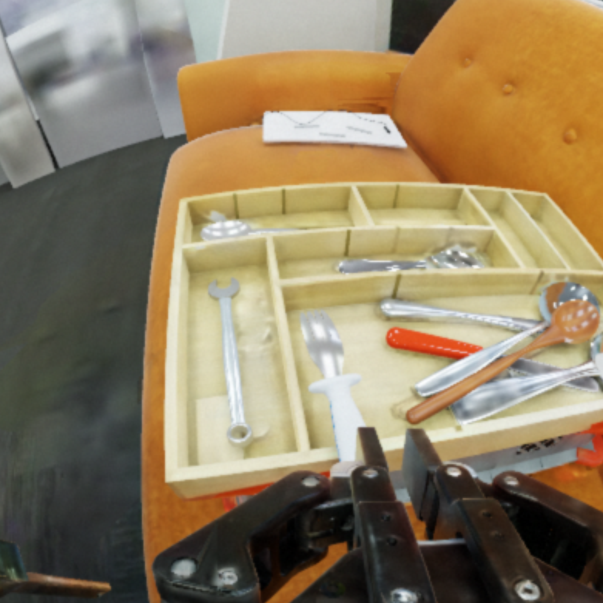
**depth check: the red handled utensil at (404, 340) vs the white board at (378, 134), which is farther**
The white board

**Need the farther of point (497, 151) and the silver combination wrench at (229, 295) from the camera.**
Point (497, 151)

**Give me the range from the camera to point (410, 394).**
11.4 inches

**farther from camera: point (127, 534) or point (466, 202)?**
Point (127, 534)

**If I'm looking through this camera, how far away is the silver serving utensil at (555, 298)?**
14.1 inches

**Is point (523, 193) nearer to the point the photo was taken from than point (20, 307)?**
Yes

